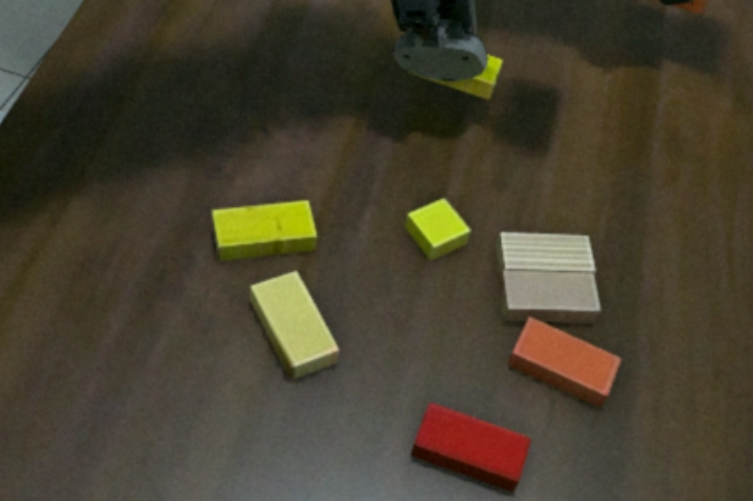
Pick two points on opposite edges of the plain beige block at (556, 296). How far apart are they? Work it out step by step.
Real size ≈ 6.1 cm
Endpoints: (499, 295), (597, 298)
Size in the image = sqrt((597 - 499)^2 + (298 - 295)^2) = 98 px
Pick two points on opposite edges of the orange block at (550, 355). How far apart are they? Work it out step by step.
Real size ≈ 6.1 cm
Endpoints: (517, 340), (612, 383)
Size in the image = sqrt((612 - 517)^2 + (383 - 340)^2) = 104 px
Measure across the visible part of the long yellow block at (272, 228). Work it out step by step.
Real size ≈ 6.0 cm
Endpoints: (214, 235), (314, 224)
Size in the image = sqrt((314 - 214)^2 + (235 - 224)^2) = 101 px
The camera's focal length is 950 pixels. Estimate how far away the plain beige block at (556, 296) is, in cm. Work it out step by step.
Distance from the camera = focal length * real size / size in the image = 950 * 6.1 / 98 = 59.1 cm
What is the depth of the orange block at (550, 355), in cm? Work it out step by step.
Distance from the camera = focal length * real size / size in the image = 950 * 6.1 / 104 = 55.7 cm
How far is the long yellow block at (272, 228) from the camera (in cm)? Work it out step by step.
Distance from the camera = focal length * real size / size in the image = 950 * 6.0 / 101 = 56.4 cm
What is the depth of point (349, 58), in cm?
69.0
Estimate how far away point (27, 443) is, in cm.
48.6
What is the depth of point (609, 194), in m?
0.66
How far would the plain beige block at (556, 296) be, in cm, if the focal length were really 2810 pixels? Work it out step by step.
Distance from the camera = focal length * real size / size in the image = 2810 * 6.1 / 98 = 174.9 cm
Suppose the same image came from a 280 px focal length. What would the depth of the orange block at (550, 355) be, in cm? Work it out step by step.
Distance from the camera = focal length * real size / size in the image = 280 * 6.1 / 104 = 16.4 cm
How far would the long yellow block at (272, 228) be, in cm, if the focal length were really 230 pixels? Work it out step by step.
Distance from the camera = focal length * real size / size in the image = 230 * 6.0 / 101 = 13.7 cm
